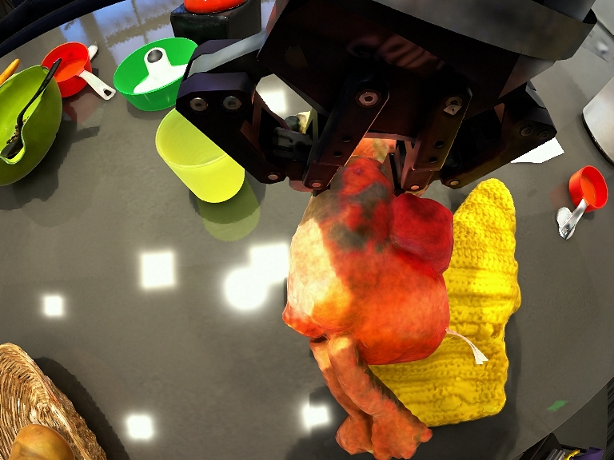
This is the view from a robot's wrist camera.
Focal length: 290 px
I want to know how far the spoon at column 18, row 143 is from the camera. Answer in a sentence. From where the picture was taken, the spoon at column 18, row 143 is about 25.9 cm away.
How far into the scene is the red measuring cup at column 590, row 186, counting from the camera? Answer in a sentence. The depth of the red measuring cup at column 590, row 186 is 33.1 cm.
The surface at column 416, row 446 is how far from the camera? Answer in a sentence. The image puts the surface at column 416, row 446 at a depth of 11.2 cm.
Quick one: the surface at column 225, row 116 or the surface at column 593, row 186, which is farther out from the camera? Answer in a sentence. In terms of distance to the camera, between the surface at column 593, row 186 and the surface at column 225, row 116 the larger belongs to the surface at column 593, row 186.
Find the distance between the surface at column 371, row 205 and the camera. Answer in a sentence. Looking through the camera, the surface at column 371, row 205 is about 12.3 cm away.
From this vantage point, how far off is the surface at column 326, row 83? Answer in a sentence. The camera is separated from the surface at column 326, row 83 by 7.5 cm.
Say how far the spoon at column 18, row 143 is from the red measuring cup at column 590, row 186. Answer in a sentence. The straight-line distance between the spoon at column 18, row 143 and the red measuring cup at column 590, row 186 is 88.9 cm.
